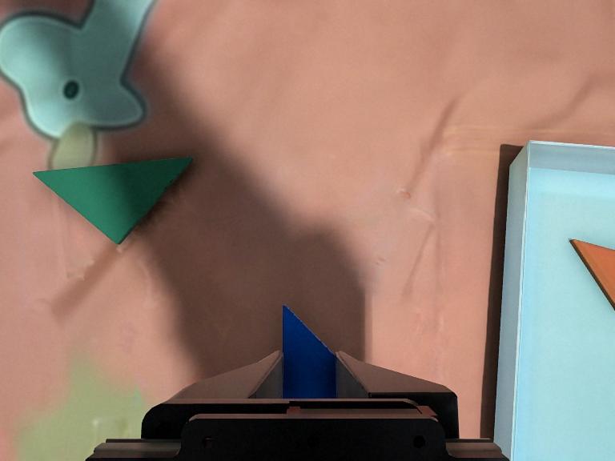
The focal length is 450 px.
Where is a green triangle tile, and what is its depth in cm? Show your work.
Location: (123, 206)
Edges: (113, 164), (120, 243)
Size in pixels = √((120 - 113)² + (243 - 164)²) = 79 px
Real size ≈ 4.1 cm
Depth = focal length · real size / size in pixels = 450 · 4.1 / 79 = 23.4 cm
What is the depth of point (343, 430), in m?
0.086
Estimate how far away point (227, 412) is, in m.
0.097
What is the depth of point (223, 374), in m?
0.130
